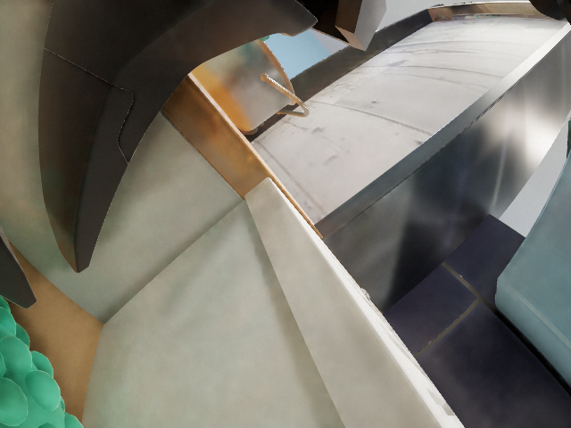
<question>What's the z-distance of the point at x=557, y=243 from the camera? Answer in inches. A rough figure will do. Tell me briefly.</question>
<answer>Its depth is about 3 inches.</answer>
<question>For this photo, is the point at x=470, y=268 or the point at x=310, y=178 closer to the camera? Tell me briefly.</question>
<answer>The point at x=470, y=268 is in front.</answer>
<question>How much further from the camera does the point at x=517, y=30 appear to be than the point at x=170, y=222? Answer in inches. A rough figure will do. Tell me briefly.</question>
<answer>The point at x=517, y=30 is 4 inches farther back.</answer>
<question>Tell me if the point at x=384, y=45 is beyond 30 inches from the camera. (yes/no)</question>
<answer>no</answer>
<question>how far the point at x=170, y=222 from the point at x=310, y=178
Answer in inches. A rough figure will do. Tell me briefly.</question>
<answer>Roughly 7 inches in a straight line.</answer>
